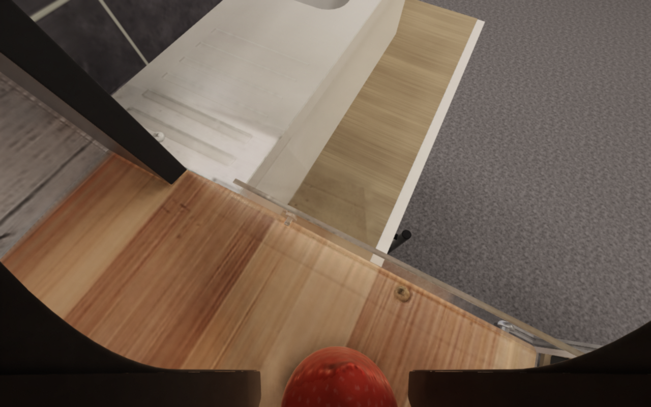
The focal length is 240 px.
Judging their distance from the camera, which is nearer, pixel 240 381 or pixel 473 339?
pixel 240 381

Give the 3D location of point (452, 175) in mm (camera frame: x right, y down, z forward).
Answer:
(440, -96, 832)

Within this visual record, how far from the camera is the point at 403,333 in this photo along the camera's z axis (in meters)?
0.11

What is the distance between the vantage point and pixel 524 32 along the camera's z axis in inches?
44.61

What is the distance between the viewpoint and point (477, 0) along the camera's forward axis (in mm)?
1226

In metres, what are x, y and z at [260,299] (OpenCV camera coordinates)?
(-0.031, 0.047, 0.117)

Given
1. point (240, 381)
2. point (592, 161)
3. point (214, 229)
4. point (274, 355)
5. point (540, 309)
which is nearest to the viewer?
point (240, 381)

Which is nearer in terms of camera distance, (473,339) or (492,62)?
(473,339)

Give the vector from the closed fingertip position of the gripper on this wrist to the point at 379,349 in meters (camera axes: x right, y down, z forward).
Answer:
(0.021, -0.002, 0.017)

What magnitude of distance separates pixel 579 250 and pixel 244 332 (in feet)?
3.39

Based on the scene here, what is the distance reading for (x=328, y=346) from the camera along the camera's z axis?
0.11 meters

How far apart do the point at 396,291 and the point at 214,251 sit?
95 millimetres

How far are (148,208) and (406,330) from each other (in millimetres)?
149

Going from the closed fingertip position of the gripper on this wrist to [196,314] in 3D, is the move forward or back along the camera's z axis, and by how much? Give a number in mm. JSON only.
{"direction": "forward", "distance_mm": 22}

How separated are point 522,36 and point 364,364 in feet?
5.30

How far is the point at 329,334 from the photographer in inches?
4.38

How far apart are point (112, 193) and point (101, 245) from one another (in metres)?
0.03

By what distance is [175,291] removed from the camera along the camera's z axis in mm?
117

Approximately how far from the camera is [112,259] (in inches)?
4.84

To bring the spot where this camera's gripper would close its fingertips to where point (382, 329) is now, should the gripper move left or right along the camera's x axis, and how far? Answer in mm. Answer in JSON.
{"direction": "right", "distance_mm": 23}

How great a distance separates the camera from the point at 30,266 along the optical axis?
12.1 centimetres

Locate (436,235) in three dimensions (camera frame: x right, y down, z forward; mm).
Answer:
(347, 99, 750)

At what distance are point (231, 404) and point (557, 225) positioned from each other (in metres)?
1.04

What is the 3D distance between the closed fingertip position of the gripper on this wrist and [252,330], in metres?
0.04

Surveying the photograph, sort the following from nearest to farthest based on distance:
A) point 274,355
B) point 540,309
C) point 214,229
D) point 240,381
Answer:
point 240,381
point 274,355
point 214,229
point 540,309

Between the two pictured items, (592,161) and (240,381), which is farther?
(592,161)

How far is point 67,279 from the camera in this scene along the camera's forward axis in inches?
4.68
